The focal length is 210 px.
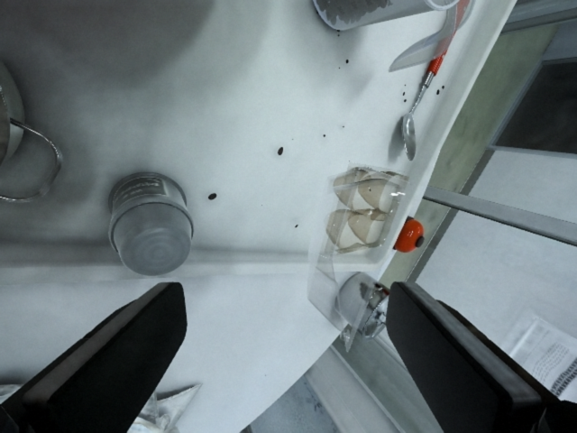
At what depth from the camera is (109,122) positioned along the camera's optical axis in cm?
12.3

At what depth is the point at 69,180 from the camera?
0.404 ft

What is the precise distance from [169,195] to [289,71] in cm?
13.6

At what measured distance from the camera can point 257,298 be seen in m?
0.259

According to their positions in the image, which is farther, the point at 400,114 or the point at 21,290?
the point at 400,114

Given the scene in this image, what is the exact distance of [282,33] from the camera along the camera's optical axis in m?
0.157

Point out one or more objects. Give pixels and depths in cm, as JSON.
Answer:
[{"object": "egg carton", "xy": [361, 200], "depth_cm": 10.7}, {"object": "spoon", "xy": [437, 61], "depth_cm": 25.3}, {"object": "grey shaker", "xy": [156, 245], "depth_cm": 9.6}, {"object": "small steel pot", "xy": [8, 120], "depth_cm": 7.9}]

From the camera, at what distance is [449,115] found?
297mm

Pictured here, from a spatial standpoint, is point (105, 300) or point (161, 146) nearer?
point (161, 146)

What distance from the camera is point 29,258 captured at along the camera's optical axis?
0.368 feet

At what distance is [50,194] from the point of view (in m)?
0.121

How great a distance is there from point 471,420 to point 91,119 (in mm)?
191

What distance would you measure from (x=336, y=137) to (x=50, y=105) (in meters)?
0.213

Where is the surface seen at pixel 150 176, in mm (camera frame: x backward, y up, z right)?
(-140, 27, -93)

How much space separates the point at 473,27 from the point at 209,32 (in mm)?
365

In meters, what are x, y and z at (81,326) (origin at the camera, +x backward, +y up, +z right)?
(-0.161, -0.085, -0.160)

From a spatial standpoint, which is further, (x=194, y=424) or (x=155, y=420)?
(x=194, y=424)

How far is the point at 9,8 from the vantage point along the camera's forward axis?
9.2cm
